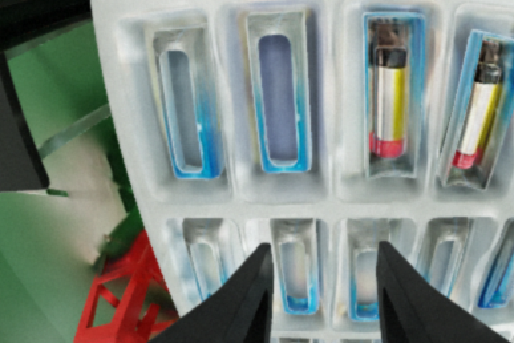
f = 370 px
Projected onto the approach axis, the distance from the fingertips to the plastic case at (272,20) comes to 71 millimetres.
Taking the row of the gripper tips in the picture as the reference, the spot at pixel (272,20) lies above it.
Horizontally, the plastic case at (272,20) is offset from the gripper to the left.
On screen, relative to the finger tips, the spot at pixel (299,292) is lower.
